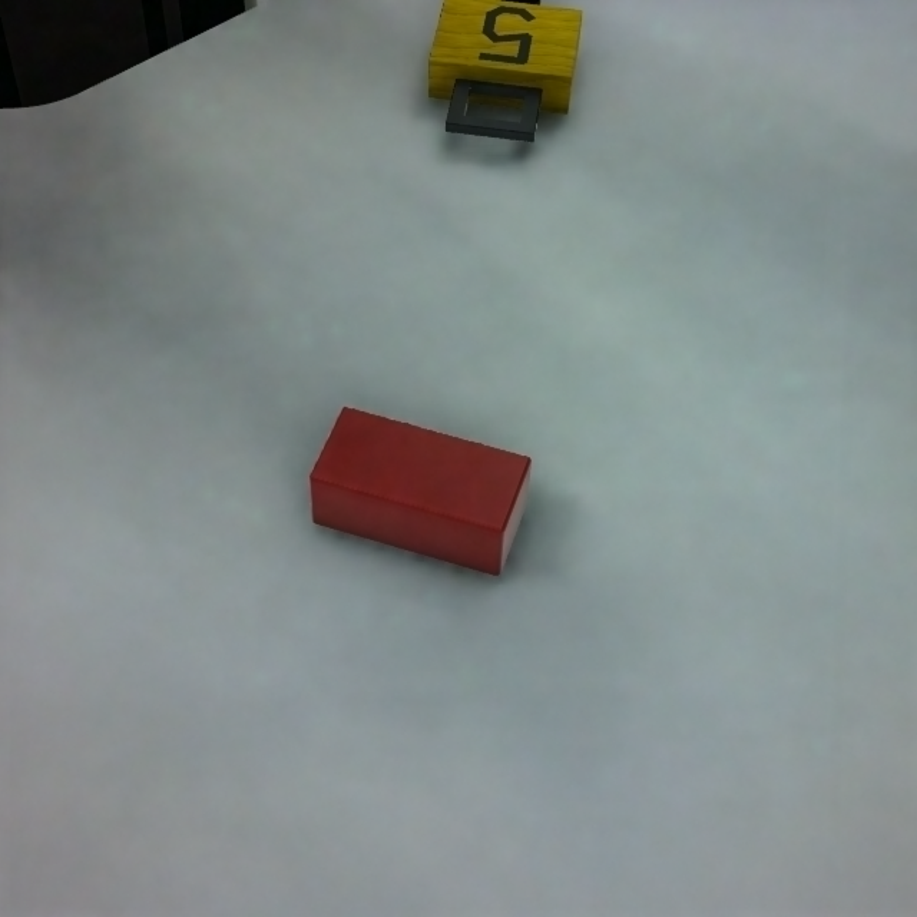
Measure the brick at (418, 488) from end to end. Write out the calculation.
Real size ≈ 4.2 cm
Endpoints: (316, 460), (521, 518)
Apparent size = √((521 - 316)² + (518 - 460)²) = 213 px
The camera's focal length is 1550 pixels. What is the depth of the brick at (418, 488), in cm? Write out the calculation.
Distance from the camera = focal length · real size / apparent size = 1550 · 4.2 / 213 = 30.6 cm
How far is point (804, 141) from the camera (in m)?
0.390
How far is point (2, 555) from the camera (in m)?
0.306
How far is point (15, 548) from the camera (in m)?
0.307
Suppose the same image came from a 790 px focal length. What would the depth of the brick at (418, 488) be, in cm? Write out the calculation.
Distance from the camera = focal length · real size / apparent size = 790 · 4.2 / 213 = 15.6 cm
